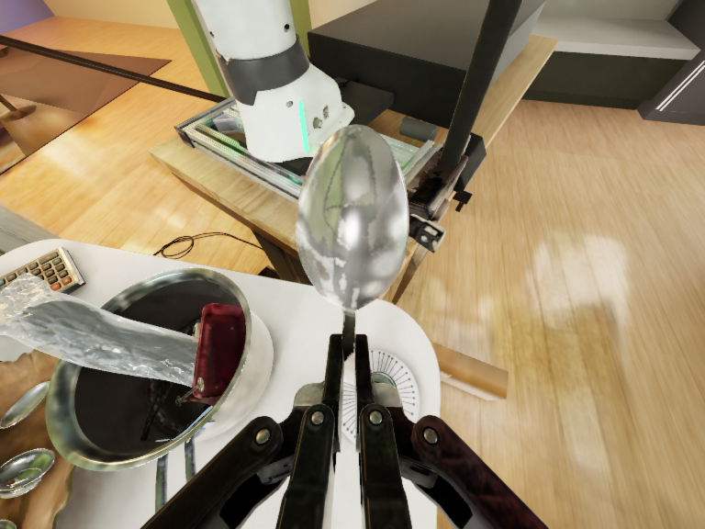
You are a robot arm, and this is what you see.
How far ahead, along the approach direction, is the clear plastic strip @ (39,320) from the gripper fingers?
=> around 67 mm
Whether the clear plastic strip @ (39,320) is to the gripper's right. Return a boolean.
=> false
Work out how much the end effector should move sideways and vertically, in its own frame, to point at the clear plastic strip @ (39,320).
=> 276 mm left, 44 mm down
